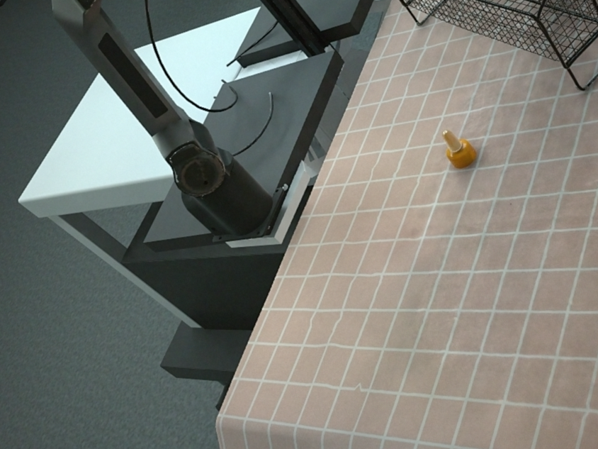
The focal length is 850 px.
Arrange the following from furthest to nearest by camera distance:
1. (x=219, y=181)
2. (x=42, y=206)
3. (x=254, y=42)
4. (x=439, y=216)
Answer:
(x=42, y=206) → (x=254, y=42) → (x=219, y=181) → (x=439, y=216)

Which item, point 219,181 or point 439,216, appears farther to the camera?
point 219,181

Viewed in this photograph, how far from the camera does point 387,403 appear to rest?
84.6cm

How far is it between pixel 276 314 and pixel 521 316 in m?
0.33

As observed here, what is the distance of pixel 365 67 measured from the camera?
1251 mm

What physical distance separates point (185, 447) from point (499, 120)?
56.88 inches

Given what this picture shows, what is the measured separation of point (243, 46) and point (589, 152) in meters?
0.73

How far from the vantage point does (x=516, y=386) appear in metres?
0.77

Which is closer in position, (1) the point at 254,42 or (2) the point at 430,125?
(2) the point at 430,125

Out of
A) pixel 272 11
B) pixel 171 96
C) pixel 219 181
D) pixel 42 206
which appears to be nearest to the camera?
pixel 219 181

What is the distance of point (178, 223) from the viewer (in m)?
1.23

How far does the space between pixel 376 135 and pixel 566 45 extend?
0.27 m

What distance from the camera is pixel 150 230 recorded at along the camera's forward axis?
127.0 cm

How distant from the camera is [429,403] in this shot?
81.4 cm

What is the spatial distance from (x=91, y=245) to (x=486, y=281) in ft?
3.70

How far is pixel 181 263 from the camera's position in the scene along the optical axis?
1692 millimetres

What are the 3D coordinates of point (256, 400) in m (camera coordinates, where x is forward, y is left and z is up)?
(0.965, 0.048, -0.200)

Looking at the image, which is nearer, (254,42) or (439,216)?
(439,216)

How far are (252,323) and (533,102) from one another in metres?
0.99

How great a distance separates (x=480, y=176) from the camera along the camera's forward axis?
0.96 m

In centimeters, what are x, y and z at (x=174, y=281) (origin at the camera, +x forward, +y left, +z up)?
(178.5, 26.0, -11.9)

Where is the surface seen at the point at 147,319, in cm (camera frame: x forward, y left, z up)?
(261.9, 46.6, -29.1)

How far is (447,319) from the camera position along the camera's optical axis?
33.99 inches
